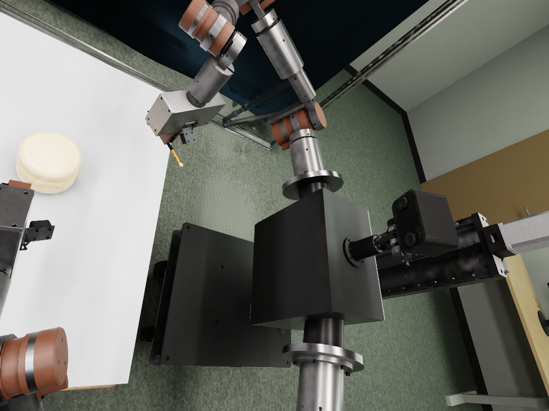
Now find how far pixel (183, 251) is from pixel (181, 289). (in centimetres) 13.1
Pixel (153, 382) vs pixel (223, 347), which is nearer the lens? pixel (223, 347)
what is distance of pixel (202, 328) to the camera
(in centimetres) 101.3
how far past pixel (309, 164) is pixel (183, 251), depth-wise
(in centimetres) 22.8
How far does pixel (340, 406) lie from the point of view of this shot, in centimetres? 58.0
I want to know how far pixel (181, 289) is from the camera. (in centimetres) 101.5
